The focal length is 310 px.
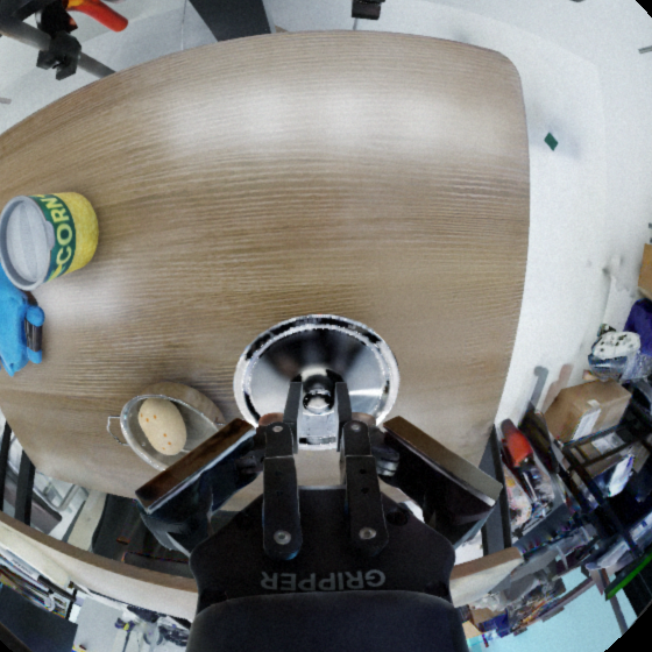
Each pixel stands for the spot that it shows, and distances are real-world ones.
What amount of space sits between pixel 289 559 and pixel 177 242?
0.651 ft

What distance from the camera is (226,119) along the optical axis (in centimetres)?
16.4

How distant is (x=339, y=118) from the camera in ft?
0.555

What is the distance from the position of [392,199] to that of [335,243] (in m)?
0.049

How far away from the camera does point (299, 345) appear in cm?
16.7

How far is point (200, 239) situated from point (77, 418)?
25.5cm

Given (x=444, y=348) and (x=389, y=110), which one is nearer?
(x=389, y=110)

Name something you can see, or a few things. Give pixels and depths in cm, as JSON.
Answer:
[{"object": "potato", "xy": [167, 419], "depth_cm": 22.4}, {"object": "corn can", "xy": [75, 225], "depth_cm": 15.5}]

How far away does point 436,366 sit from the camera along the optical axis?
245 millimetres

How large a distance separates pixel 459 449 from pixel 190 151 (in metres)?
0.357

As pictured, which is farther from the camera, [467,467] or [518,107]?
[518,107]

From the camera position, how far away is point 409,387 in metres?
0.252

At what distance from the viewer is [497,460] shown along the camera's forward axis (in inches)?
10.60

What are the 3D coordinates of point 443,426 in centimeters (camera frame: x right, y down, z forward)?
(11.2, 9.7, 27.3)

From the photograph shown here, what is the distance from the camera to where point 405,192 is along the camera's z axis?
7.51 inches

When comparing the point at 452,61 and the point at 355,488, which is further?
the point at 452,61

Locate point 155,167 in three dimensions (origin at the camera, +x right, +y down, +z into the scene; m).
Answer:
(-0.117, -0.109, 0.172)

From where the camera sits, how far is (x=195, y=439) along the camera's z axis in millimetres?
263
